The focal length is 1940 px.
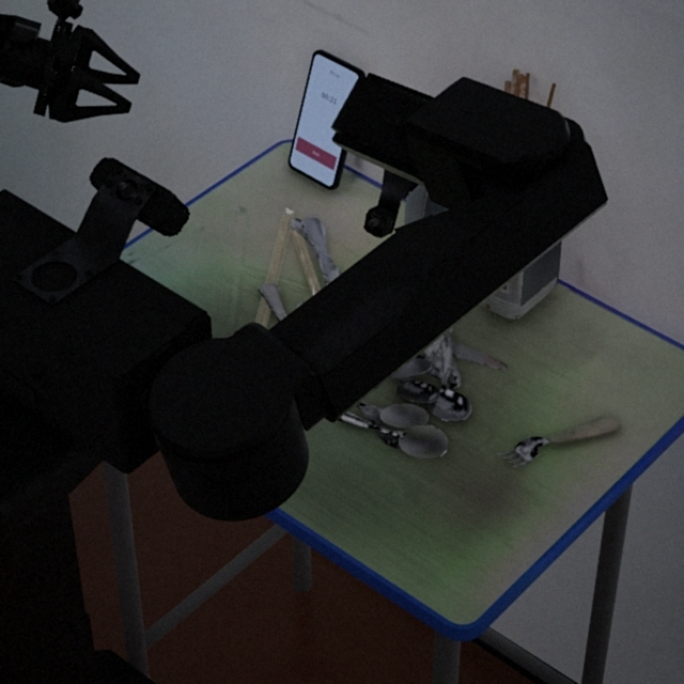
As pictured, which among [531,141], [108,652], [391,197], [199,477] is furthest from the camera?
[108,652]

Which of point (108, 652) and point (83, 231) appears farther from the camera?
point (108, 652)

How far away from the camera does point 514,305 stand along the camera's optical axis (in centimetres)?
218.5

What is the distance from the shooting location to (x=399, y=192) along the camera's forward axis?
6.758 ft

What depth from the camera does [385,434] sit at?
81.93 inches

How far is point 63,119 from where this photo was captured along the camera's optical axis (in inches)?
84.94

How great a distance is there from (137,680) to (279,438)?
3.312 feet

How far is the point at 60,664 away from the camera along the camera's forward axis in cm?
184.6

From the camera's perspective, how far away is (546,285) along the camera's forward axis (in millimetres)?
2214

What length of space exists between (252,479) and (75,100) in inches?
28.11

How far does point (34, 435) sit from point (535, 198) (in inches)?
19.10

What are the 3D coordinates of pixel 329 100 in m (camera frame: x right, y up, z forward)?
(-0.015, 0.292, 2.345)

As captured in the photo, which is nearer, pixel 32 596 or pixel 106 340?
pixel 106 340

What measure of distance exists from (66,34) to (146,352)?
0.67 meters

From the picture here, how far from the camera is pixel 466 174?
1.75 metres

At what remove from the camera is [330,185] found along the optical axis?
237.7 centimetres

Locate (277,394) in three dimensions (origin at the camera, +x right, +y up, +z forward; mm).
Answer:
(-53, -43, 1575)
